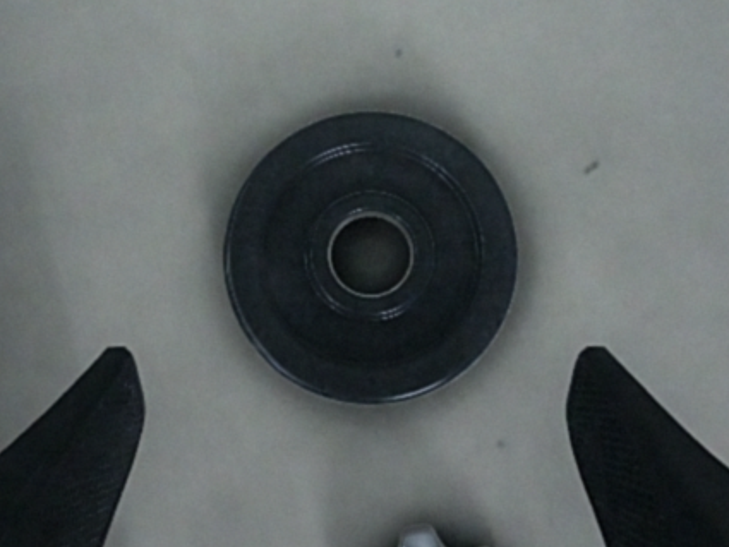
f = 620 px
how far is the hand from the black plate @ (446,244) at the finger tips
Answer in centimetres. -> 6.6
